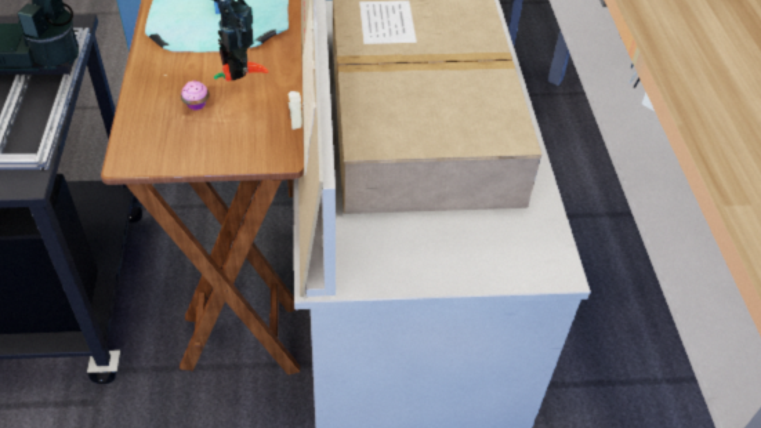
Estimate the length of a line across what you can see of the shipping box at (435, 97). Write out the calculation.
Physical size ≈ 33.3 cm
Opposite edges: (337, 101), (524, 95)
Size in the image = √((524 - 337)² + (101 - 95)²) = 187 px
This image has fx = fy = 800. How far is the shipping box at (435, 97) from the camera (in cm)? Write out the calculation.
Distance = focal length × physical size / size in the image = 800 × 33.3 / 187 = 142.5 cm
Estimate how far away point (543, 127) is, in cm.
241.3
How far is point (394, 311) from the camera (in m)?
1.330
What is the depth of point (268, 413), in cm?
177.8
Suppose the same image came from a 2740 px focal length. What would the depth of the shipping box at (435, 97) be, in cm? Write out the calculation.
Distance = focal length × physical size / size in the image = 2740 × 33.3 / 187 = 487.9 cm
